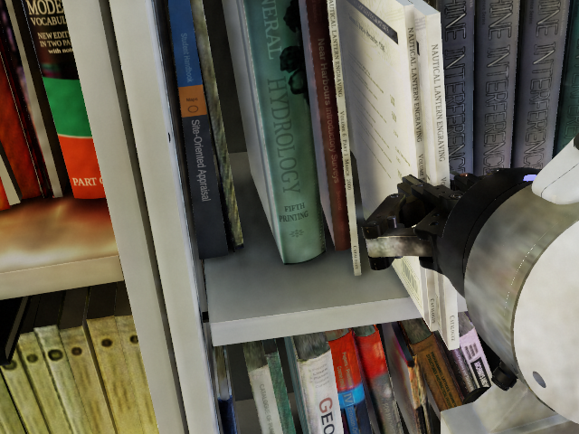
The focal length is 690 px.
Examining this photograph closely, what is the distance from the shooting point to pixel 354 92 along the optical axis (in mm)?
565

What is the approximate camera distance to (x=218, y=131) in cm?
56.2

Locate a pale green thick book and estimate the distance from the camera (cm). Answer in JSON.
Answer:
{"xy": [278, 153], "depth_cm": 54.0}

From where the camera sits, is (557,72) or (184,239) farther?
(557,72)

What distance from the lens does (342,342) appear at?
2.444 feet

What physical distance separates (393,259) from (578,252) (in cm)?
15.8

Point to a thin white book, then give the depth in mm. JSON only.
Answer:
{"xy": [433, 36], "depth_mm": 374}

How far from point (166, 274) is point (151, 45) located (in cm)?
15.6

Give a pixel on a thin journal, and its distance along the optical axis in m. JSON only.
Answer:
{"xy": [355, 259], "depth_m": 0.572}

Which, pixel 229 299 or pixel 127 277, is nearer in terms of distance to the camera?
pixel 127 277

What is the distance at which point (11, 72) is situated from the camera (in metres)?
0.532

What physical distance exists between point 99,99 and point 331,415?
427 mm

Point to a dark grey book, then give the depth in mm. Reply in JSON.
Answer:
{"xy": [207, 215], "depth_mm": 588}

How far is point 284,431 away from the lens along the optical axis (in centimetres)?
70.6

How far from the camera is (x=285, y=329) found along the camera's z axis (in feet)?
1.803

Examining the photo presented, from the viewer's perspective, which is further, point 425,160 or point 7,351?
point 7,351

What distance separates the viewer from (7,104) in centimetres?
54.8

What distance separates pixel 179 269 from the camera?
1.530 ft

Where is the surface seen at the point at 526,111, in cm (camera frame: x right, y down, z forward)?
(22.1, -9.8, 63.4)

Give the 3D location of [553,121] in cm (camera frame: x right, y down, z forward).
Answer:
(25.1, -9.1, 64.6)

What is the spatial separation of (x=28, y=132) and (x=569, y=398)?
0.468 meters
